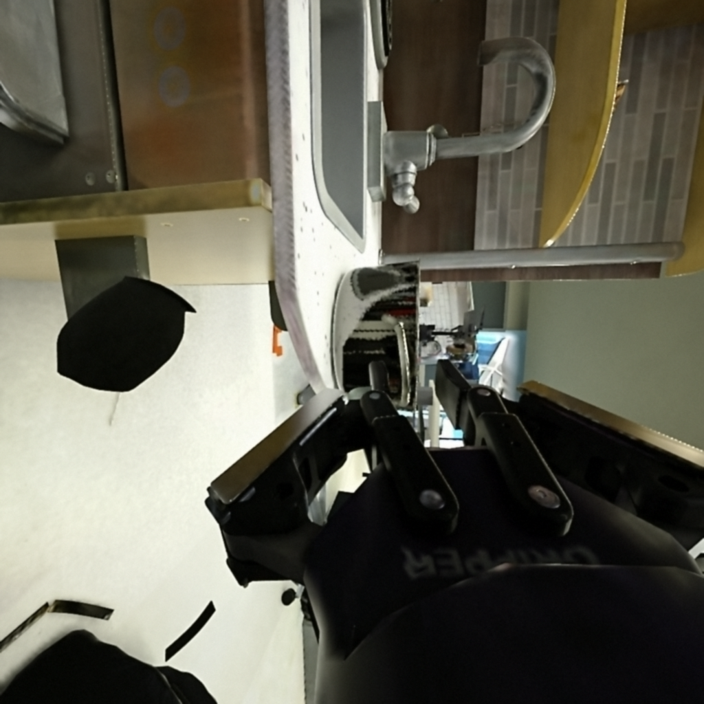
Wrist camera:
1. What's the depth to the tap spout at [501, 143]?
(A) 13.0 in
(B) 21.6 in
(A)
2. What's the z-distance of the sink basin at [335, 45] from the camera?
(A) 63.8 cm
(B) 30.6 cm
(B)
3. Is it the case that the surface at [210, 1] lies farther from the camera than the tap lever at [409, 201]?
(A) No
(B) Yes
(A)
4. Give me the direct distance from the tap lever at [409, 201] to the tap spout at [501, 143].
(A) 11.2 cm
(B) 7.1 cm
(A)
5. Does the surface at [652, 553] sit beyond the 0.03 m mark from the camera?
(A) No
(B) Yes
(B)
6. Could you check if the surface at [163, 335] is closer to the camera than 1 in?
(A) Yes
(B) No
(B)
